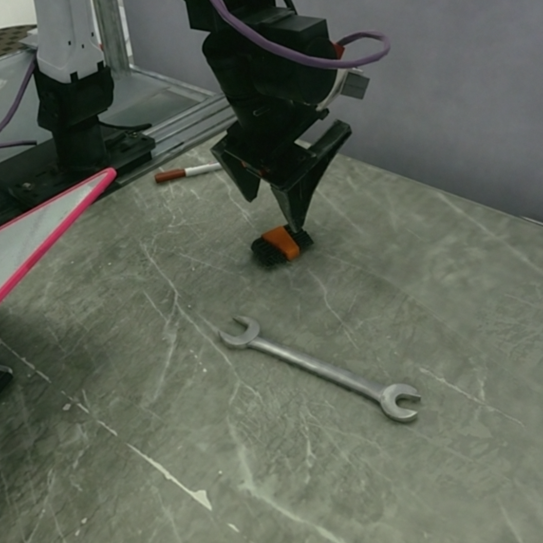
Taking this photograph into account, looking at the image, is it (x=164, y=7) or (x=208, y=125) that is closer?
(x=208, y=125)

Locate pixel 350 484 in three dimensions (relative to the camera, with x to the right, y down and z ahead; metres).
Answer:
(0.063, 0.169, 0.566)

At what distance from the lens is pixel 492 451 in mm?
583

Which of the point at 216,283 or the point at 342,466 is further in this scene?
the point at 216,283

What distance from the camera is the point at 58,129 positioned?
0.864 m

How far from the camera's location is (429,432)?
0.601 metres

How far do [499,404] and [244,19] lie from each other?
401 mm

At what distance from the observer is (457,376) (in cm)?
64.8

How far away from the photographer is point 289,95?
60.1 cm

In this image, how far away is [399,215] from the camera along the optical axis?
2.796ft

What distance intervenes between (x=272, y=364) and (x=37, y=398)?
219 millimetres

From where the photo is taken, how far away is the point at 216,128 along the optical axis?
41.28 inches

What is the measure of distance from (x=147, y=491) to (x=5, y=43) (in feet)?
6.641

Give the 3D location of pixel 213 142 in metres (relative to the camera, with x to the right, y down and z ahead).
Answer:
(-0.084, -0.187, 1.019)

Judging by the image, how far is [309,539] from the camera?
532 mm

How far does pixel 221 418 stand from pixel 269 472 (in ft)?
0.236

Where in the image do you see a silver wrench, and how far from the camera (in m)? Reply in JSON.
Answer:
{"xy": [287, 353], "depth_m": 0.673}
